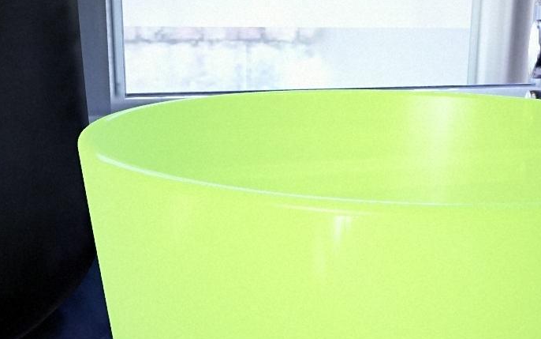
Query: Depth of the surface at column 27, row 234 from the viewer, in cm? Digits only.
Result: 38.0
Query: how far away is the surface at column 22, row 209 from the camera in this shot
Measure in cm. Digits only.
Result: 37.7
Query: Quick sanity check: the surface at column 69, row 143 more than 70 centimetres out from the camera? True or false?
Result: False.
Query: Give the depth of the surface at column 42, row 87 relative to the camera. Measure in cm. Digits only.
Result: 37.6
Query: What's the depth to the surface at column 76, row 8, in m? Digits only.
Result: 0.386
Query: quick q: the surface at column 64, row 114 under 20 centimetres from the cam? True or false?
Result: False.
